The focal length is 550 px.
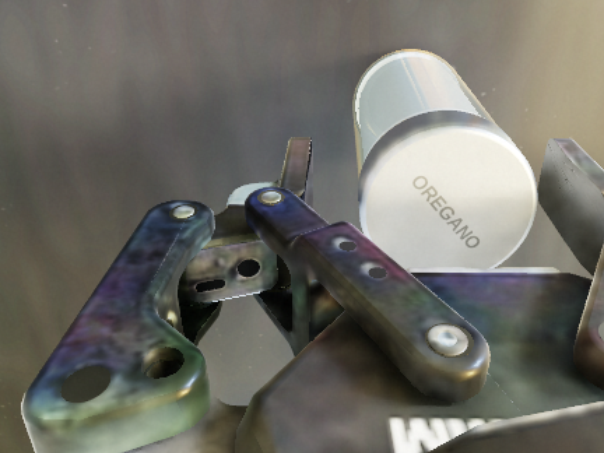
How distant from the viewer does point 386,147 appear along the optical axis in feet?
0.432

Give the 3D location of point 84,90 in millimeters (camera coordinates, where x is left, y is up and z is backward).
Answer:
(85, 54, -220)

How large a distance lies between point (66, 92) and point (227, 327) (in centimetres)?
12.9

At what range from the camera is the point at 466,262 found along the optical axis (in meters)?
0.142

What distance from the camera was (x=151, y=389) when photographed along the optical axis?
78 millimetres

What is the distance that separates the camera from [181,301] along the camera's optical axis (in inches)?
4.93

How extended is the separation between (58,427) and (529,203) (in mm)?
109

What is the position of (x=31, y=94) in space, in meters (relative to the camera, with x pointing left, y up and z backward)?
(0.106, 0.053, -0.223)

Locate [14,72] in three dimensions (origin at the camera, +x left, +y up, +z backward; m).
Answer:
(0.111, 0.060, -0.218)

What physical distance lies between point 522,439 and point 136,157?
0.701 ft

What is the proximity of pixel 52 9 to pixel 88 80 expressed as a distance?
0.092 ft

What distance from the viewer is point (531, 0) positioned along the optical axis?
192 millimetres

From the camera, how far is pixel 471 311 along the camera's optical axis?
9.2 centimetres

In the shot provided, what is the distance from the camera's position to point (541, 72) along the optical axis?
205 mm

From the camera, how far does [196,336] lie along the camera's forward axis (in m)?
0.120

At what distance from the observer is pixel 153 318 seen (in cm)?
9.0

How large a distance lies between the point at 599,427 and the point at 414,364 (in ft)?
0.114
